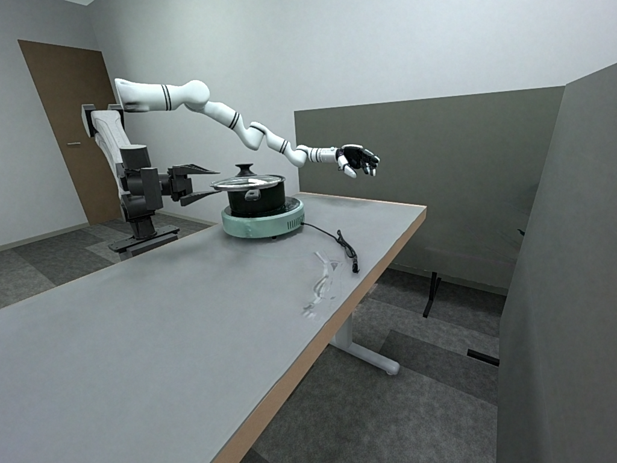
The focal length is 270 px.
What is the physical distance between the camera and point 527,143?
1155 millimetres

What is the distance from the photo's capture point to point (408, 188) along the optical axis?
59.04 inches

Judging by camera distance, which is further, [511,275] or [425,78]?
[425,78]

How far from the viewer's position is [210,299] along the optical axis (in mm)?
539

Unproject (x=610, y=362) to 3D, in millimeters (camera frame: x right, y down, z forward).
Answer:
(396, 171, 352)

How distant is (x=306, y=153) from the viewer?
1.173m

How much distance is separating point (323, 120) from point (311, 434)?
5.172ft

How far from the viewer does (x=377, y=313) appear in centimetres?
161.5

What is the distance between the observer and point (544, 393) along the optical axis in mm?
572

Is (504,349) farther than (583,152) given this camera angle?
Yes

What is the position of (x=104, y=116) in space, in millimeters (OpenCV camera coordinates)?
(-559, -315, 736)

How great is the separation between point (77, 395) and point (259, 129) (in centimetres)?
99.6

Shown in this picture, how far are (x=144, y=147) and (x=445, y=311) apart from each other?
1.685 m

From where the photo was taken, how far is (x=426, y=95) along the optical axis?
5.174 feet

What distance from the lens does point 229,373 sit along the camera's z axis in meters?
0.374

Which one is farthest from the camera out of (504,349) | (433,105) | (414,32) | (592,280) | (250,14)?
(250,14)

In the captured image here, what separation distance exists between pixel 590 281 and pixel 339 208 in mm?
705
